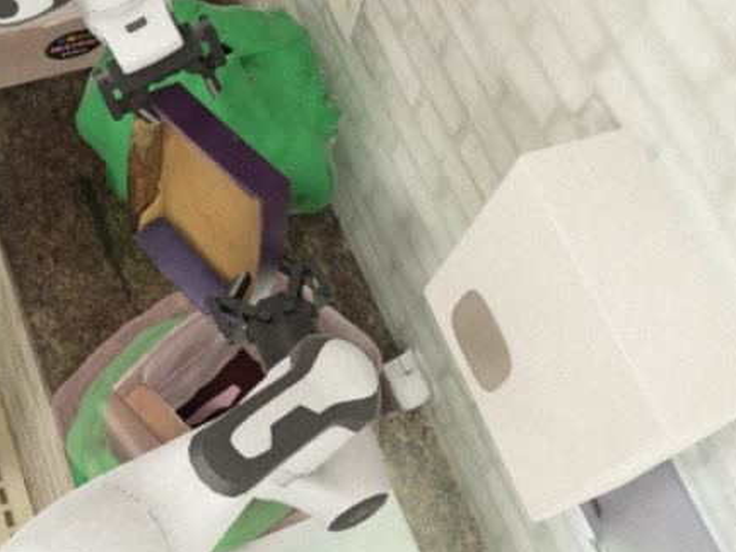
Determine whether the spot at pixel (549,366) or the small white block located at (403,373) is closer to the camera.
spot at pixel (549,366)

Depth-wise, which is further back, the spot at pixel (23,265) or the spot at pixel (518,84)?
spot at pixel (23,265)

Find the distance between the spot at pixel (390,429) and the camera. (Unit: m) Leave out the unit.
1.67

